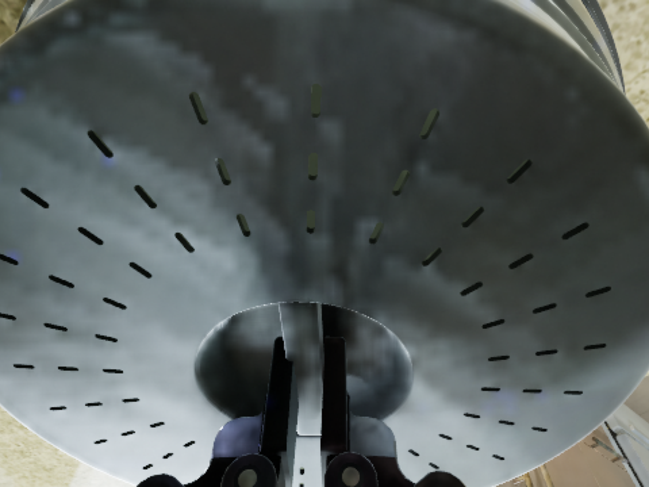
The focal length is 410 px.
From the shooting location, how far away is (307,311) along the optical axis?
0.352 feet

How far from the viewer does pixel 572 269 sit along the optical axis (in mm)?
96

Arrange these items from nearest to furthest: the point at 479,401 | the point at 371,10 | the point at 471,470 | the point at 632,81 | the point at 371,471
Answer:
the point at 371,10 → the point at 371,471 → the point at 479,401 → the point at 471,470 → the point at 632,81

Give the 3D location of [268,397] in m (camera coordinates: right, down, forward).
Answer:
(-0.015, 0.042, 0.111)

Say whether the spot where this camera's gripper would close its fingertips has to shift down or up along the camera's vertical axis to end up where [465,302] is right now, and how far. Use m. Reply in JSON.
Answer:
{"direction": "up", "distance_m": 0.022}

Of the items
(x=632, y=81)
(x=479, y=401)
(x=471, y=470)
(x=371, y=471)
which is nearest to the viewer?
(x=371, y=471)

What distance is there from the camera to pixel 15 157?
0.08 m

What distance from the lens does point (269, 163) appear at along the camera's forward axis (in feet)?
0.27

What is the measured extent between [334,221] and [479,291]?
0.138 feet

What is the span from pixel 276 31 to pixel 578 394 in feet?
0.44

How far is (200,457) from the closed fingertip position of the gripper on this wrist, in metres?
0.06

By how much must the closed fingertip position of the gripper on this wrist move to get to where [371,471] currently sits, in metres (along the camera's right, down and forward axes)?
(0.015, 0.015, -0.043)

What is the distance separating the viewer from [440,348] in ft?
0.38

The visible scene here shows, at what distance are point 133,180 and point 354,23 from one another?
5.4cm

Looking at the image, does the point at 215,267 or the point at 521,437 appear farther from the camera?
the point at 521,437

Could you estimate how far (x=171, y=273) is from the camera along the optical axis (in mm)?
101

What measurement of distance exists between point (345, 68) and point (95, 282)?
8.0 cm

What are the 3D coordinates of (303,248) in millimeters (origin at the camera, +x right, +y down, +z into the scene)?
(-5, 1, 95)

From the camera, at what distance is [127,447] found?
15.1 cm

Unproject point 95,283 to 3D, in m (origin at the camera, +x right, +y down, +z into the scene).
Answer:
(-0.057, 0.010, 0.103)

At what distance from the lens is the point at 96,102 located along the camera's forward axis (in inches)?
3.02

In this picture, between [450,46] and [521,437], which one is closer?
[450,46]

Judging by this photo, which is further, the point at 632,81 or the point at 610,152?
the point at 632,81

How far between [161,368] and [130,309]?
2.5 centimetres

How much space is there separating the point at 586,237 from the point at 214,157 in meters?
0.08

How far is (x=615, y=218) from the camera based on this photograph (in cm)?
8.8

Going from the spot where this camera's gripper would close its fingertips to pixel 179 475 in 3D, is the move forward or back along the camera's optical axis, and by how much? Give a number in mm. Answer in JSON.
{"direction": "forward", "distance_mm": 28}
